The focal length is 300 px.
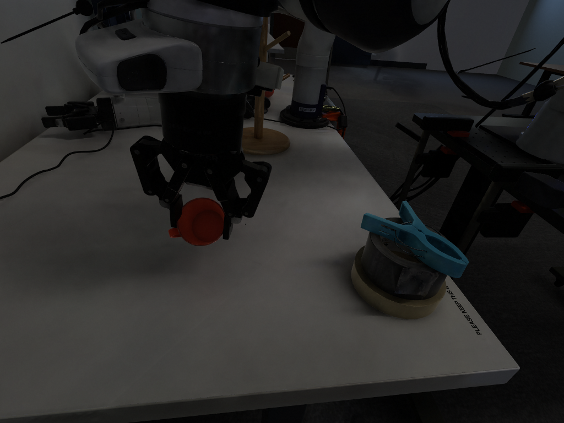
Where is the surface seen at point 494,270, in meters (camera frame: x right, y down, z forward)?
(1.093, 0.304, 1.555)

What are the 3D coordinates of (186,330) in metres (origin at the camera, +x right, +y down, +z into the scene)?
(-0.105, 0.130, 0.332)

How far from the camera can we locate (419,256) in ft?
1.129

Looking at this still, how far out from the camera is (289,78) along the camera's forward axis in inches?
59.26

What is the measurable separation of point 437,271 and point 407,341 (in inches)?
3.39

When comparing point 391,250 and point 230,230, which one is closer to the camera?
point 230,230

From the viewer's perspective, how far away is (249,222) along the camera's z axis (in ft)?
1.650

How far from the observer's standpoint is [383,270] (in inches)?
14.06

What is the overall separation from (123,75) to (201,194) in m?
0.376

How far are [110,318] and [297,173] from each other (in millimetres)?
446

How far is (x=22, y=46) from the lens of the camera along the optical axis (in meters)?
0.689

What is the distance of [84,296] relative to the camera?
358mm

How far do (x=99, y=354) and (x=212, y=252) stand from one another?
17.8cm

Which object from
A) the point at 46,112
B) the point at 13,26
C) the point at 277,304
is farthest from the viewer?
the point at 46,112

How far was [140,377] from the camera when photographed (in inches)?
11.32

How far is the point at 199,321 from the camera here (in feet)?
1.121

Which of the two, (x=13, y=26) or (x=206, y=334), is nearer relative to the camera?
(x=206, y=334)
